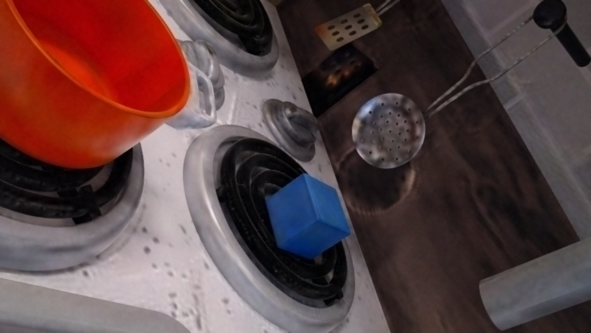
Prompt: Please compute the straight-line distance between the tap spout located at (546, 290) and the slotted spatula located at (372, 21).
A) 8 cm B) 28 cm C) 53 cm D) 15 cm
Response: B)

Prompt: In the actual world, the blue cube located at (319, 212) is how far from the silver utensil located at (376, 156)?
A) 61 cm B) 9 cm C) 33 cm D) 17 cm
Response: B)

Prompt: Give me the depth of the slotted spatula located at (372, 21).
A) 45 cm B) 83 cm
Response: A)

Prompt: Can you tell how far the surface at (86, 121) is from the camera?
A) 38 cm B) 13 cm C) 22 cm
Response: C)

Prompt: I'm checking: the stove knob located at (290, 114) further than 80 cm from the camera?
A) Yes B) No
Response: B)

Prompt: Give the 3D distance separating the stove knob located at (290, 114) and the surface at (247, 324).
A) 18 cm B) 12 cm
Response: A)

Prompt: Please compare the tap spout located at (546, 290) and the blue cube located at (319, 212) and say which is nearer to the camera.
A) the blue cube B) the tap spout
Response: B)

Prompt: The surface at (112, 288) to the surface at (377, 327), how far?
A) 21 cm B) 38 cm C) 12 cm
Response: A)

